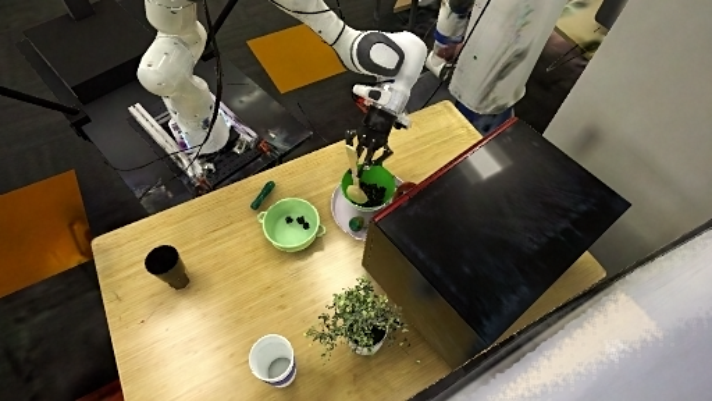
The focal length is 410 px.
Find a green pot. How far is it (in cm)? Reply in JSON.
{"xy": [294, 240], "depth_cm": 114.2}
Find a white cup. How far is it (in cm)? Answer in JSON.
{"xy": [267, 358], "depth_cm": 92.9}
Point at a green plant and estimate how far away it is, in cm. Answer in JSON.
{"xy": [376, 330], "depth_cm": 93.5}
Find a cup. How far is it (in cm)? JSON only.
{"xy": [164, 263], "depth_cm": 102.6}
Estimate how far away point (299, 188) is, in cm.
123.9
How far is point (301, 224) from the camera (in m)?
1.17
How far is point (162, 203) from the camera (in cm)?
128.9
